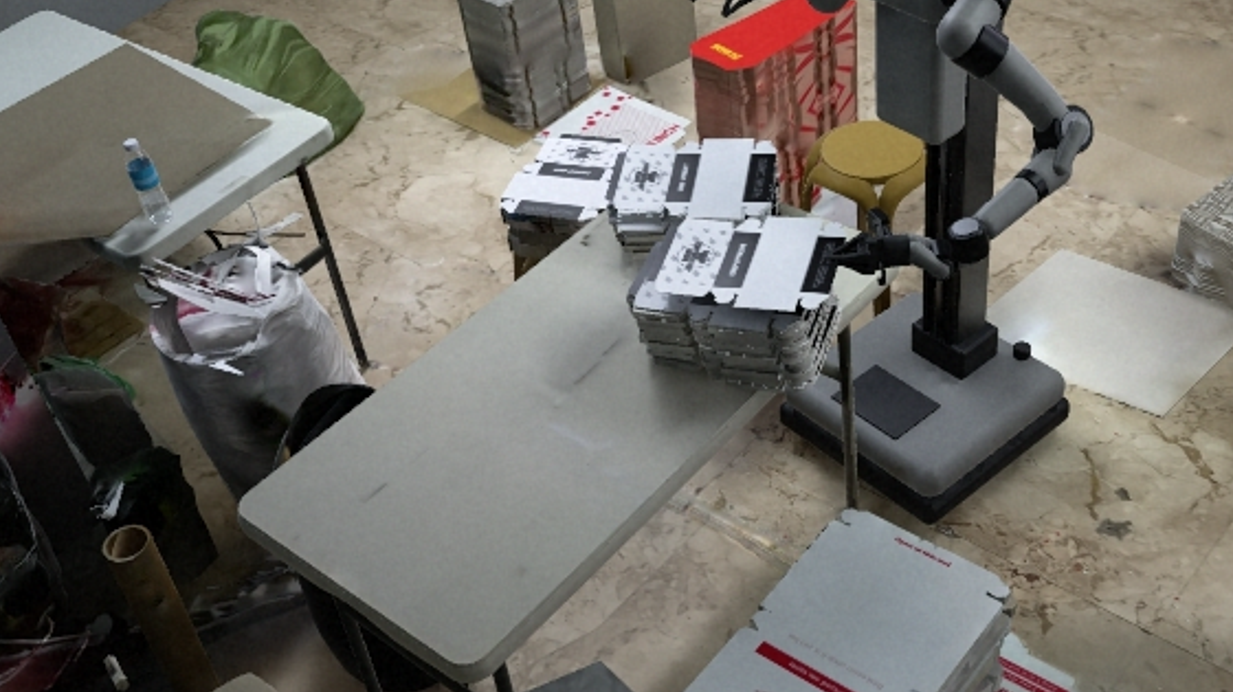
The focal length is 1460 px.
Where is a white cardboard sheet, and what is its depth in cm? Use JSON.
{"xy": [1159, 350], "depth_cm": 360.0}
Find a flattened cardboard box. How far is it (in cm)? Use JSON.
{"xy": [768, 273], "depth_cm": 254.3}
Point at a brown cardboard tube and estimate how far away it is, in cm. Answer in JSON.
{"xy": [143, 570], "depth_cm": 282.1}
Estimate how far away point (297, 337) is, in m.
3.151
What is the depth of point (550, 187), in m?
3.441
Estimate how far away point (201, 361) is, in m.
3.069
